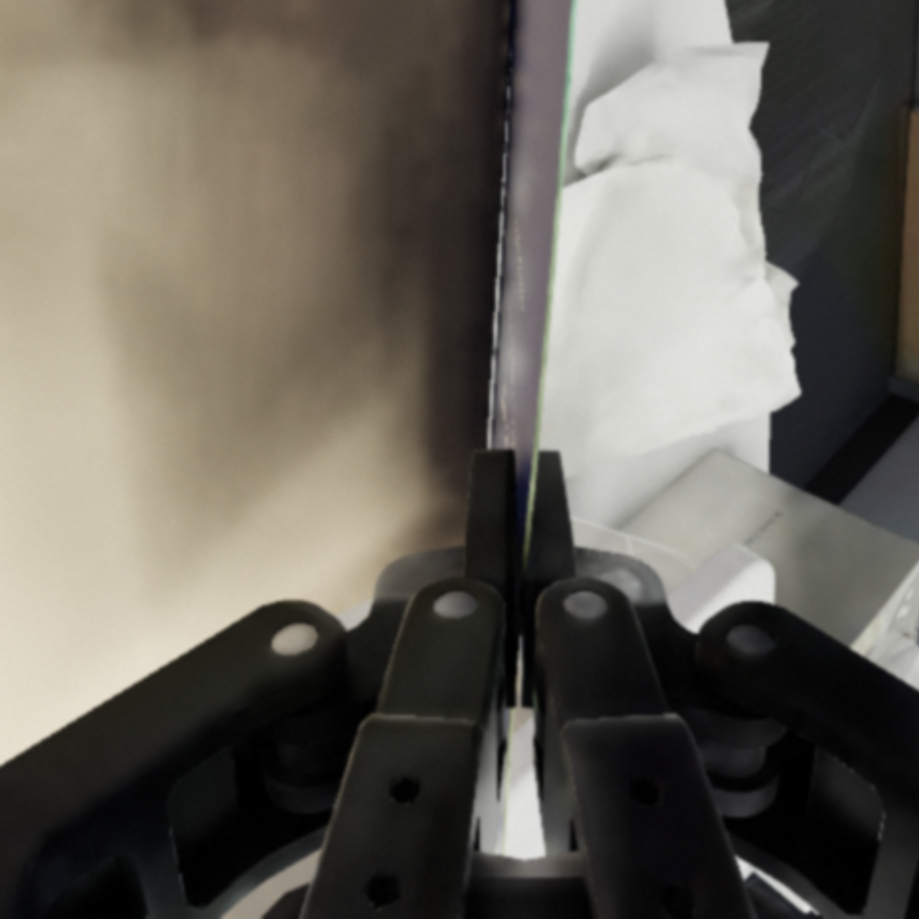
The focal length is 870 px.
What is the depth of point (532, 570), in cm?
11.4
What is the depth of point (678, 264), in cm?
36.0
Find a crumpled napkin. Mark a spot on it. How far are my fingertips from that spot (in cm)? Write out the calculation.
Where the fingertips would meet: at (516, 495), depth ≈ 15.0 cm
Crumpled napkin: at (700, 124), depth ≈ 34.1 cm
Forward = object depth - fingertip depth = 34.1 - 15.0 = 19.1 cm
Right of the fingertips ≈ 7.5 cm
Down from the fingertips ≈ -11.3 cm
Straight-line distance = sqrt(forward^2 + right^2 + down^2) = sqrt(19.1^2 + 7.5^2 + (-11.3)^2) = 23.4 cm
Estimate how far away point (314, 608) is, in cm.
10.3
